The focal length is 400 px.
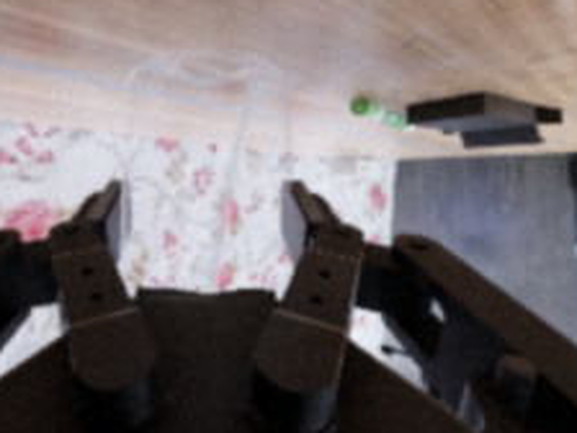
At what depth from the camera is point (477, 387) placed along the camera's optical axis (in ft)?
0.288

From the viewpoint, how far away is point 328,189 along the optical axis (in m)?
1.130

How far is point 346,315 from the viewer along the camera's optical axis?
7.9 cm

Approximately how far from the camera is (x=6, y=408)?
5.7 centimetres

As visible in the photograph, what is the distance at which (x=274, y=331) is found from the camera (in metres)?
0.069

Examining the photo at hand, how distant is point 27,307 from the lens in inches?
3.88

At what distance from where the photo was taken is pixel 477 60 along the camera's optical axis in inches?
10.74

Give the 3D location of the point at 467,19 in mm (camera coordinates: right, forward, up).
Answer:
(78, 203, 98)

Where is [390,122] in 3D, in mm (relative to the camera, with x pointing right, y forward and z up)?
(84, 409, 98)

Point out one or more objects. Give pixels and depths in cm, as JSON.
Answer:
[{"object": "black rectangular container", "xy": [431, 114], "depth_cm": 39.1}]

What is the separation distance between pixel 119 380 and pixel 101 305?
2.0cm

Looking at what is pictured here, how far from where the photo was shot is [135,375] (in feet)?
0.185
